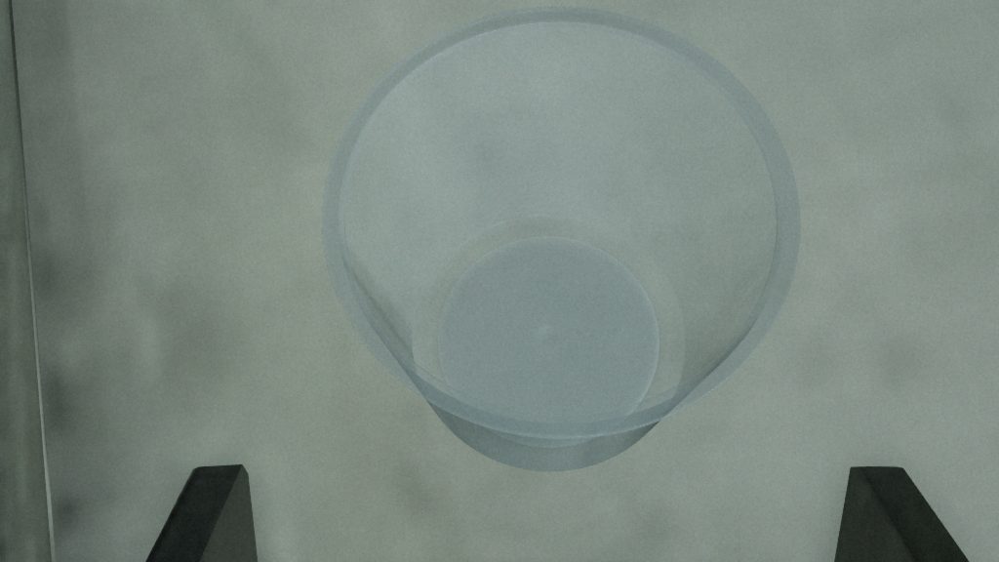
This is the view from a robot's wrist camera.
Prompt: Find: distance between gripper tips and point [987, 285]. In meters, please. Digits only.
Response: 0.111

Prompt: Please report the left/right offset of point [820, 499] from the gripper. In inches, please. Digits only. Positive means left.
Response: -2.2

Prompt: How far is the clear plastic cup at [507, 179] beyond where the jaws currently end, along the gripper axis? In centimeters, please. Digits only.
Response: 5.7

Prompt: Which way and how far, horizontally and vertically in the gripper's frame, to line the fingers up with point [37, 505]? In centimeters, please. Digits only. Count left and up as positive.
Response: [9.8, -2.7]

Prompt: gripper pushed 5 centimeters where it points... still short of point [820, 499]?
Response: no

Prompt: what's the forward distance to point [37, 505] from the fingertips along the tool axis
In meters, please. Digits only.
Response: 0.025

